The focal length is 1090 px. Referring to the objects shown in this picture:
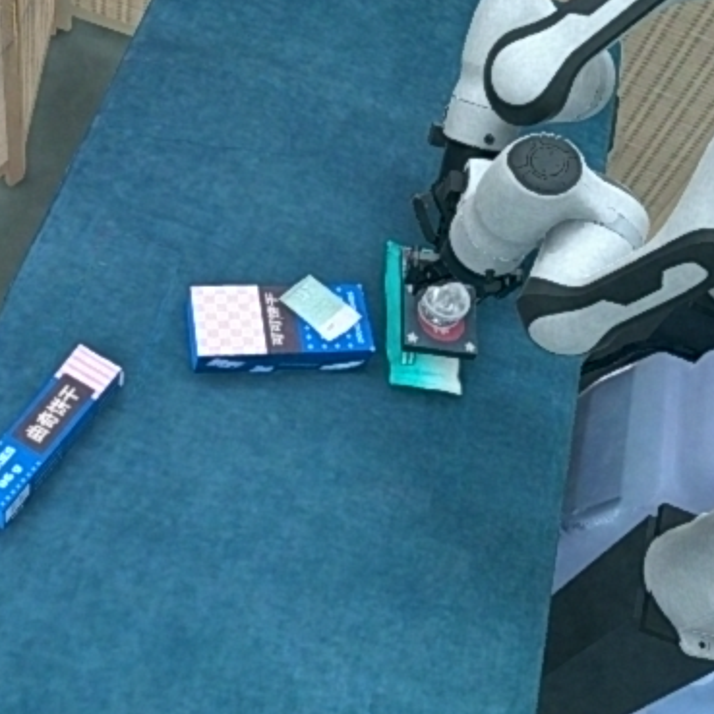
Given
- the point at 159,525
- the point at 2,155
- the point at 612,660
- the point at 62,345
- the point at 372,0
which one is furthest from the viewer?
the point at 2,155

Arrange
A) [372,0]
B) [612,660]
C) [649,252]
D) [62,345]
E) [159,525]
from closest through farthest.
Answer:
1. [649,252]
2. [159,525]
3. [62,345]
4. [612,660]
5. [372,0]

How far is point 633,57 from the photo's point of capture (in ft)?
7.282

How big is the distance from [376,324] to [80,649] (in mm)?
544

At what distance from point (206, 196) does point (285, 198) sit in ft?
0.350

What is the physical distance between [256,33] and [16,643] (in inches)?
37.05

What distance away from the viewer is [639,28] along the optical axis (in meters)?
2.163

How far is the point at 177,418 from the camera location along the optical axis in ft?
4.138

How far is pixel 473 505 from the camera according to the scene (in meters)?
1.297

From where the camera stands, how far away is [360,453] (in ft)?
4.254

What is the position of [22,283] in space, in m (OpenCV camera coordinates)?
(-0.398, -0.087, 1.303)

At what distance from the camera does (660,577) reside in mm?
1269

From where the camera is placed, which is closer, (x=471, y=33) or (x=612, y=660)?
(x=471, y=33)

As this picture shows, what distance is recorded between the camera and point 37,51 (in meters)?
2.261

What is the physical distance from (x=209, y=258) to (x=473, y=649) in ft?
1.901

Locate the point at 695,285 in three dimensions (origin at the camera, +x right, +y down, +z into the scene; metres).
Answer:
(0.294, -0.062, 0.946)

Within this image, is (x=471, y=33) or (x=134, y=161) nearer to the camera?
(x=471, y=33)

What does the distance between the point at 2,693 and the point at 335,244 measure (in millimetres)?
692

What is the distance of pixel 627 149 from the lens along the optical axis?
2411 millimetres

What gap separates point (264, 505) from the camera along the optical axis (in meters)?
1.232

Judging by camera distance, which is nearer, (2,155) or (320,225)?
(320,225)

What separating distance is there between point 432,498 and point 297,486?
6.44 inches

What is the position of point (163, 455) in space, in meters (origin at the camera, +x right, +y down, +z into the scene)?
(-0.219, 0.112, 1.234)
